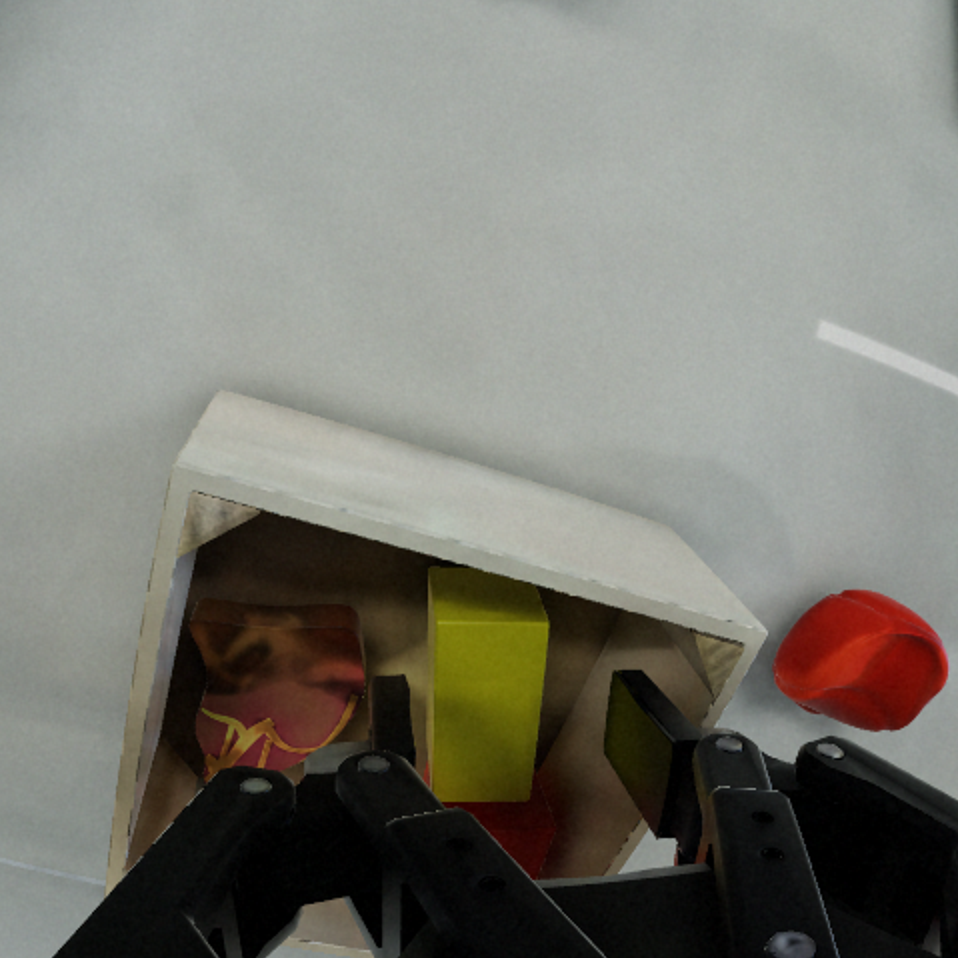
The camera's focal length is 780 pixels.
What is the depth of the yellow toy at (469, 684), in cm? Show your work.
Physical span: about 3.0 cm
Edge pixels: (428, 684), (543, 686)
Span in the image = sqrt((543 - 428)^2 + (686 - 684)^2) = 115 px
Depth = focal length * physical span / span in the image = 780 * 3.0 / 115 = 20.3 cm
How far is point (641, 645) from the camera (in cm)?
20.8
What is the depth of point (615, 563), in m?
0.168
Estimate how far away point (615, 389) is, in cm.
19.9
